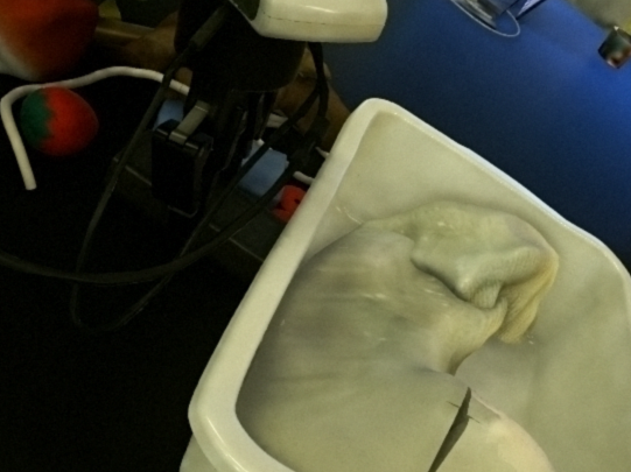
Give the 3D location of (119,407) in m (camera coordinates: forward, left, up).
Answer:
(0.354, 0.106, -0.093)

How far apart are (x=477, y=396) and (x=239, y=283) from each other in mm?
182

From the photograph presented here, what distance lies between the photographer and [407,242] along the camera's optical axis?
503 millimetres

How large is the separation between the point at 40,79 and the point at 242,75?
201 mm

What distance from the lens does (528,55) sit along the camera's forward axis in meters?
1.203

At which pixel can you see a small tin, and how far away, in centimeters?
(612, 50), 147.1 centimeters

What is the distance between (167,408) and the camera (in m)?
0.368

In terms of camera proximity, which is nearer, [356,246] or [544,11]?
[356,246]

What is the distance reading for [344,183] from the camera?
0.556 metres

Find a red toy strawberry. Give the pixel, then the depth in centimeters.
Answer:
(55, 126), 42.1 centimeters

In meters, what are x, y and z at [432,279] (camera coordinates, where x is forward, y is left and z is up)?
(0.492, -0.088, -0.033)

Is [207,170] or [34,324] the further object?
[207,170]

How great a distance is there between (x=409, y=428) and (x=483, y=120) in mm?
625

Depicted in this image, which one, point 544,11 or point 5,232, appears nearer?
point 5,232

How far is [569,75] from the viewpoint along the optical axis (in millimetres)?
1255

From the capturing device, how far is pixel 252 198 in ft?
1.567

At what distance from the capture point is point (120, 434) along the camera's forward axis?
345mm

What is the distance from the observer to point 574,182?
0.903 m

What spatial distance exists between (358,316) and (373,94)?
0.406m

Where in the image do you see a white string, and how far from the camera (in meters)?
(9, 121), 0.404 meters
